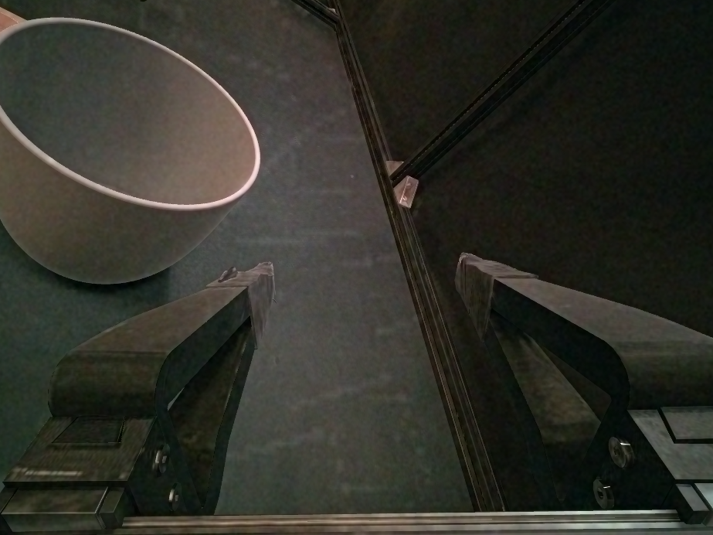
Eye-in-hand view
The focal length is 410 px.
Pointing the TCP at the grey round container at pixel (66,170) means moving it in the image up.
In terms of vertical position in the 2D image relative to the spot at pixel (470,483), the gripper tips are further up.
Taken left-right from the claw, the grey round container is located 113 mm left.
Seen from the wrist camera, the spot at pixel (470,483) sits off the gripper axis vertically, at 256 mm down.
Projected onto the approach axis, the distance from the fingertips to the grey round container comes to 21 mm.
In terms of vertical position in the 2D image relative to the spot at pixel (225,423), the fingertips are further up.
